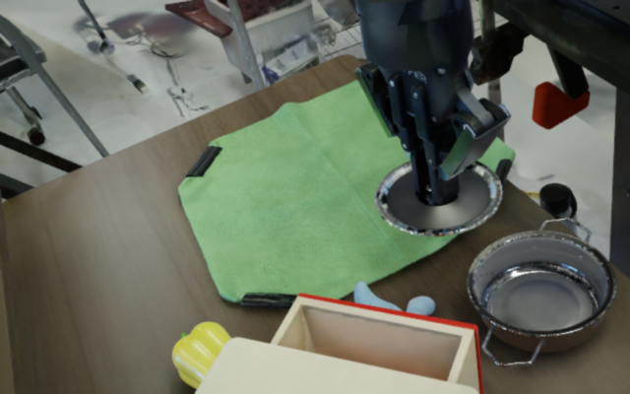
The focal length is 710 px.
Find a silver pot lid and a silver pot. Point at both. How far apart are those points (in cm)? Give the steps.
Silver pot lid: pixel (399, 188), depth ~ 57.0 cm
Silver pot: pixel (547, 277), depth ~ 53.8 cm
Gap across the image ~ 12.8 cm
Depth gap = 57.0 - 53.8 = 3.2 cm
Straight-line distance = sqrt(gap across the image**2 + depth gap**2) = sqrt(12.8**2 + 3.2**2) = 13.2 cm
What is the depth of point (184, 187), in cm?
72.0
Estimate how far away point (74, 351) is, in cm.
59.4
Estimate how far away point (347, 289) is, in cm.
57.2
